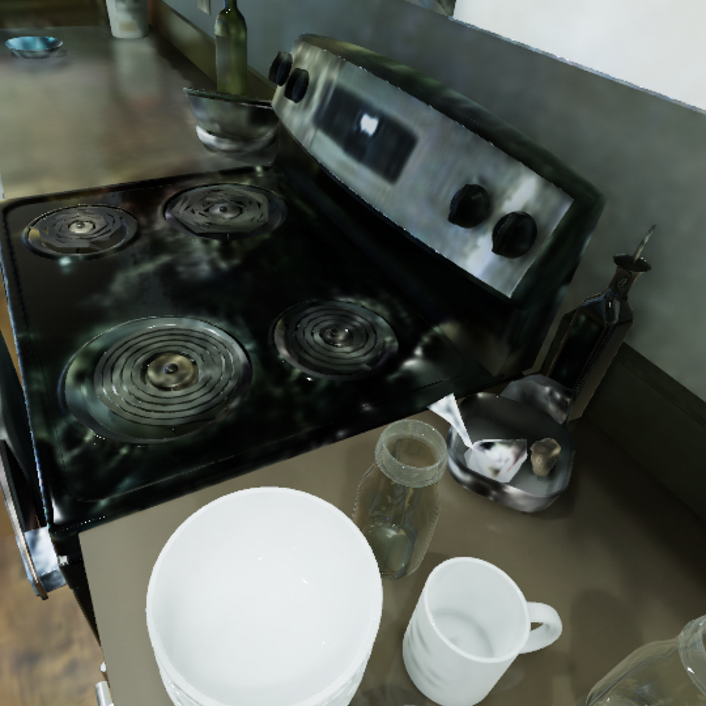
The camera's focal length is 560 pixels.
closer: the white mug at x=471, y=642 or the metal cooking vessel at x=254, y=126	the white mug
the range knob at x=471, y=198 camera distance	703 millimetres
the white mug at x=471, y=642–the surface at x=621, y=552 distance	206 millimetres
camera depth of the surface at x=702, y=209	583 millimetres
